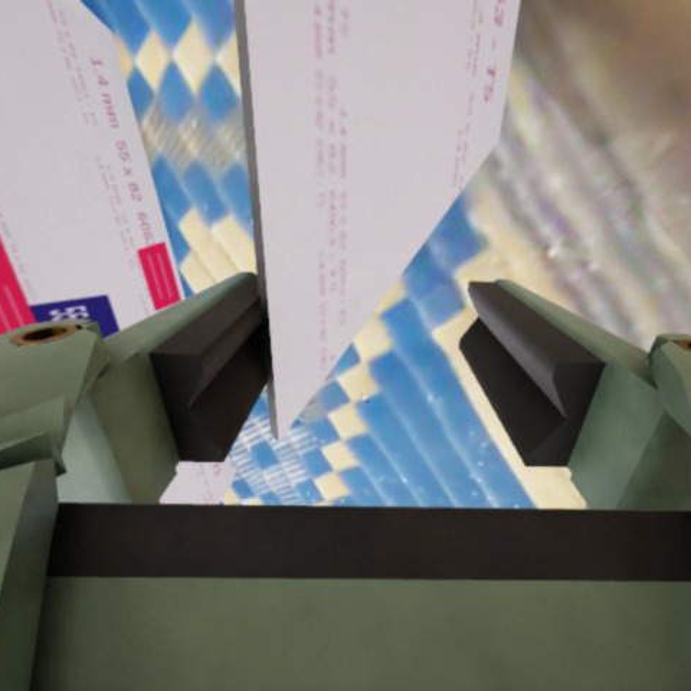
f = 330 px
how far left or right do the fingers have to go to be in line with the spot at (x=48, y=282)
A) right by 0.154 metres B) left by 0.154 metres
B
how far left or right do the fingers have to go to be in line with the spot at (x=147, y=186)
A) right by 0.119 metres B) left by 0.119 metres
B
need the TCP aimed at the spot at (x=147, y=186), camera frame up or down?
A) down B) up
B
